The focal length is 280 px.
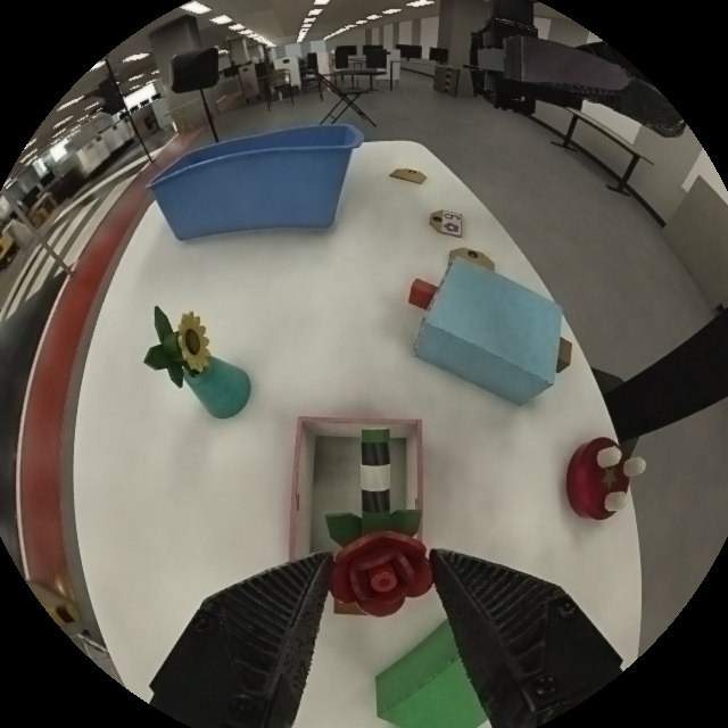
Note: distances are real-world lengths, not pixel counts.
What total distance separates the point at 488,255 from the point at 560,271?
155.3 centimetres

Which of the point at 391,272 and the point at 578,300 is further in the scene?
the point at 578,300

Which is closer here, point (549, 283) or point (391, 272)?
point (391, 272)

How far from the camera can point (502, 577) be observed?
60 mm

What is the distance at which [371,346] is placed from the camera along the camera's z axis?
0.239 m

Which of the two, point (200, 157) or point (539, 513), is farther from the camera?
point (200, 157)

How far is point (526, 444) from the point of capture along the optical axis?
19.8 centimetres

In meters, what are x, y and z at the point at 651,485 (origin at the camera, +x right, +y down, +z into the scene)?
(1.485, 0.626, 0.773)

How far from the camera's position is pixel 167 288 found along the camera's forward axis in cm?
28.1

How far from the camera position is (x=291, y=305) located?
10.23 inches

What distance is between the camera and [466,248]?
0.290 metres

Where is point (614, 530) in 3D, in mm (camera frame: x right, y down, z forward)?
(241, 160, 153)

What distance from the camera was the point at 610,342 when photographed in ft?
3.692

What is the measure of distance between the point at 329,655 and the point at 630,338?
198.5cm

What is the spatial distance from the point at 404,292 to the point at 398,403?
112 mm

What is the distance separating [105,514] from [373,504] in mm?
293

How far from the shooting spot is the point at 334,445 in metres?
0.199
